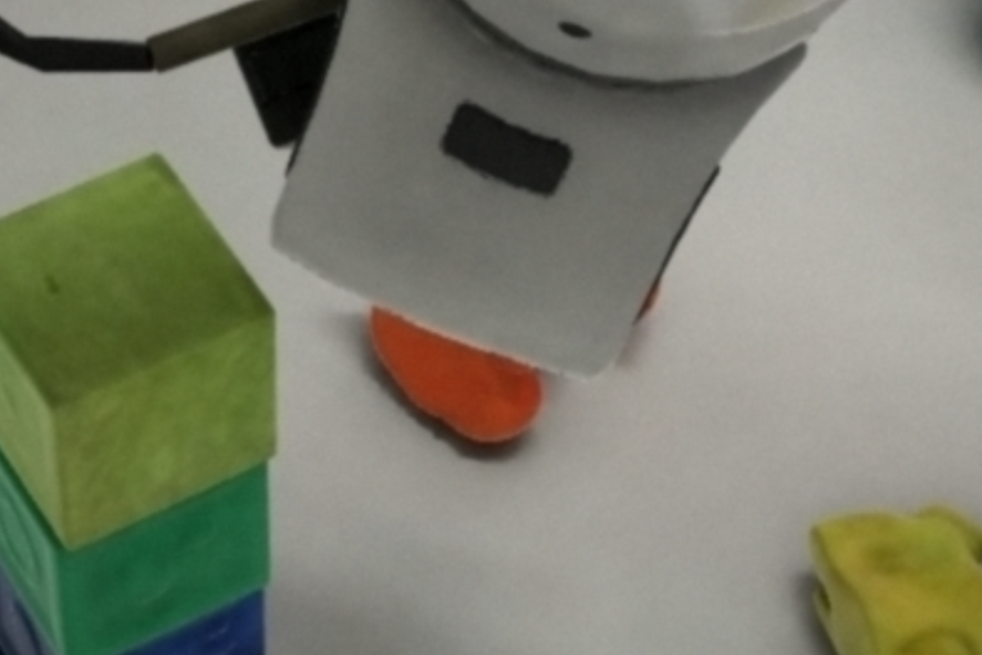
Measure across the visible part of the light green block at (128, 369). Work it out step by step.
Physical size ≈ 7.5 cm
Edge pixels: (48, 198), (188, 498)
Size in pixels = √((188 - 48)² + (498 - 198)²) = 331 px
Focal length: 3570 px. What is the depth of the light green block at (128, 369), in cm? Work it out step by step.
Distance from the camera = focal length × physical size / size in pixels = 3570 × 7.5 / 331 = 80.9 cm
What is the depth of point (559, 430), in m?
1.023
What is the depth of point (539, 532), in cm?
100.1
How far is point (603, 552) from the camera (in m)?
0.998
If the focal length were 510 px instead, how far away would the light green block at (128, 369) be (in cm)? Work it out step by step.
Distance from the camera = focal length × physical size / size in pixels = 510 × 7.5 / 331 = 11.6 cm
